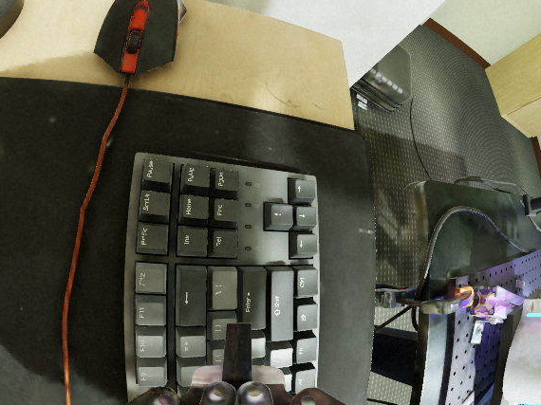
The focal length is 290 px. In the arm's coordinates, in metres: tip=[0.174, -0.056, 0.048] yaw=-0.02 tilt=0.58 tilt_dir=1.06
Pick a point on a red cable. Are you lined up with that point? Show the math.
Red cable: at (65, 307)
Where the gripper would land: (226, 323)
Error right in the image ~ -0.101 m
Error up in the image ~ -0.001 m
Image right, in the arm's axes = (cos(yaw), sin(yaw)) = (cos(-0.02), sin(-0.02)) = (1.000, -0.020)
Image up, in the arm's axes = (-sin(yaw), cos(yaw)) = (0.020, 1.000)
Move = error right * image right + error up * image up = -0.101 * (1.000, -0.020) + (-0.001) * (0.020, 1.000) = (-0.101, 0.001) m
Target = tip + move = (0.174, -0.056) + (-0.101, 0.001) = (0.073, -0.055) m
Distance to move = sqrt((-0.101)**2 + 0.001**2) = 0.101 m
Lined up (within 0.02 m)? 0.101 >= 0.02, so no
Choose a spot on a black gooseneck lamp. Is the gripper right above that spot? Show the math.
Black gooseneck lamp: at (1, 6)
Where the gripper would land: (226, 323)
Error right in the image ~ -0.231 m
Error up in the image ~ 0.244 m
Image right, in the arm's axes = (cos(yaw), sin(yaw)) = (cos(-0.02), sin(-0.02)) = (1.000, -0.020)
Image up, in the arm's axes = (-sin(yaw), cos(yaw)) = (0.020, 1.000)
Move = error right * image right + error up * image up = -0.231 * (1.000, -0.020) + 0.244 * (0.020, 1.000) = (-0.226, 0.249) m
Target = tip + move = (0.174, -0.056) + (-0.226, 0.249) = (-0.052, 0.193) m
Distance to move = sqrt((-0.226)**2 + 0.249**2) = 0.336 m
Lined up (within 0.02 m)? 0.336 >= 0.02, so no
